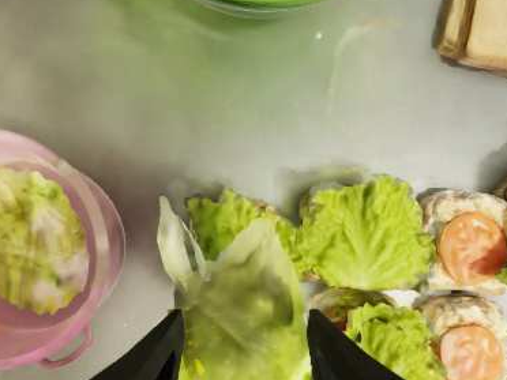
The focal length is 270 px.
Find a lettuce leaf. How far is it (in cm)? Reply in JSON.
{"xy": [29, 233], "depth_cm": 22.6}
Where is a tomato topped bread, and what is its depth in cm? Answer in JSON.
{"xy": [443, 315], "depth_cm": 24.3}
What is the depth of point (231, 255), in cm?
11.1
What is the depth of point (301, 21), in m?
0.257
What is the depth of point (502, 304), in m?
0.269
